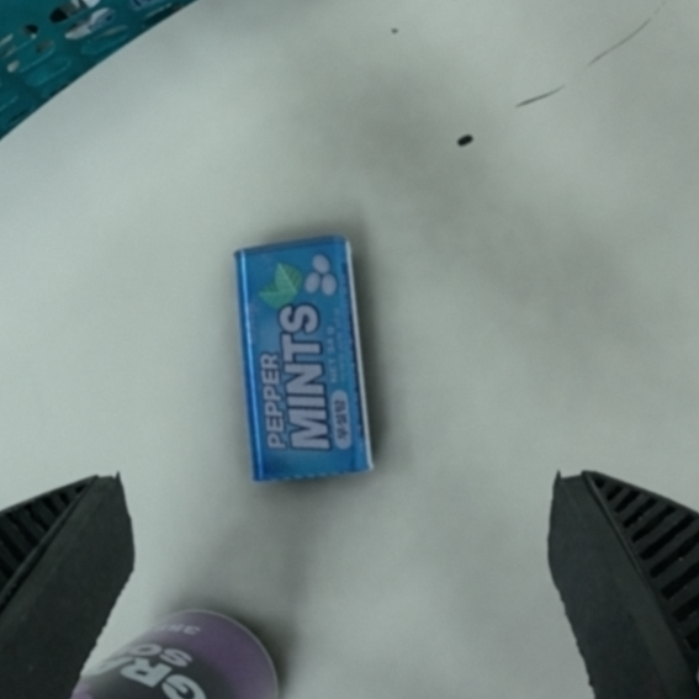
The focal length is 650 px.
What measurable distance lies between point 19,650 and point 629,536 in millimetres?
98

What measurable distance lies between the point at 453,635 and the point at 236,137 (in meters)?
0.205

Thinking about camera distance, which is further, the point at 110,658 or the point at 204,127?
the point at 204,127

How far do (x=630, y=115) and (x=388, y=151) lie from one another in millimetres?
97

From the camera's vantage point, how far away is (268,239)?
239 mm

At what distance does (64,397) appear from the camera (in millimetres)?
240

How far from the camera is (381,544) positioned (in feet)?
0.717

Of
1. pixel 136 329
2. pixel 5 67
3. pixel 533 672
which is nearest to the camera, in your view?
pixel 533 672

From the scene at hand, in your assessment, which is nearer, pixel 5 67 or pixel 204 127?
pixel 204 127

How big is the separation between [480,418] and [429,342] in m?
0.032

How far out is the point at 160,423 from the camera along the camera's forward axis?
0.234m

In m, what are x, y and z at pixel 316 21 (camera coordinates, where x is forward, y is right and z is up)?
(0.251, -0.014, 0.139)

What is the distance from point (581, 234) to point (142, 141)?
0.577ft

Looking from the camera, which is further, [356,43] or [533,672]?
[356,43]

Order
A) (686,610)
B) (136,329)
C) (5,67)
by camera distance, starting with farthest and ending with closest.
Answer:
(5,67) → (136,329) → (686,610)

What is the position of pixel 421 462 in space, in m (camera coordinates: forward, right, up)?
(0.221, 0.025, -0.039)

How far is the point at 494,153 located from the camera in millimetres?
234

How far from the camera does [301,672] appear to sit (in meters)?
0.215

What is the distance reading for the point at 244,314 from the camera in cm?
21.2

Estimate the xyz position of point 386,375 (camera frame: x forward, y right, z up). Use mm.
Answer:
(227, 13, -9)

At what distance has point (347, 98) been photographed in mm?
244

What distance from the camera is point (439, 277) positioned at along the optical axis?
0.753 feet

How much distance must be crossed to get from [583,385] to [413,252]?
0.252 feet
